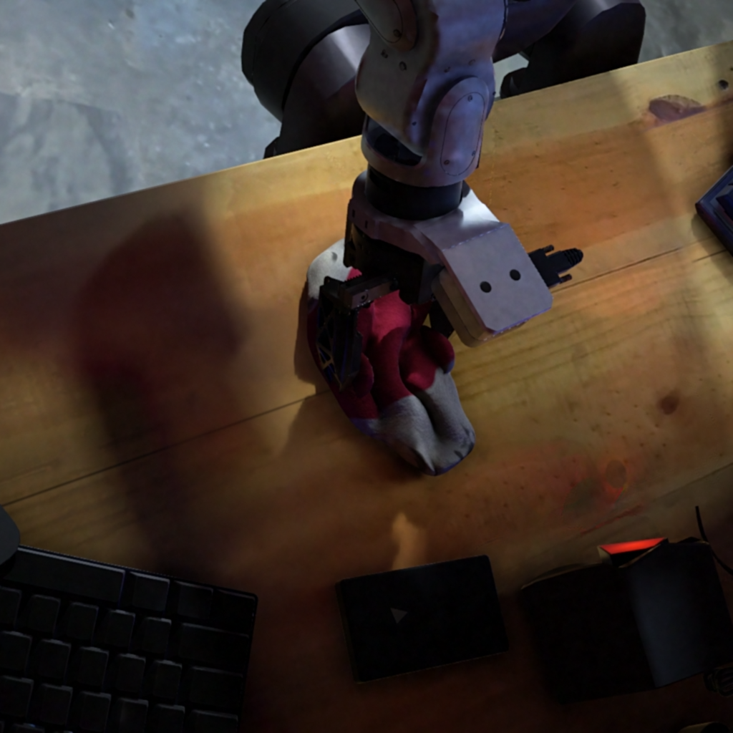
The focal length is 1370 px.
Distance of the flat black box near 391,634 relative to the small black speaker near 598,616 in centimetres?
11.2
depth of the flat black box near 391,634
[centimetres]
74.6
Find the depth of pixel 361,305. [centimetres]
71.9
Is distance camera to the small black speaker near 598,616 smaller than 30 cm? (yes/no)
No.
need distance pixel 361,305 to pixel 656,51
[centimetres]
148.2
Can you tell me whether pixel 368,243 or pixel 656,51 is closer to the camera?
pixel 368,243
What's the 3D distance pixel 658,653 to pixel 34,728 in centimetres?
31.3
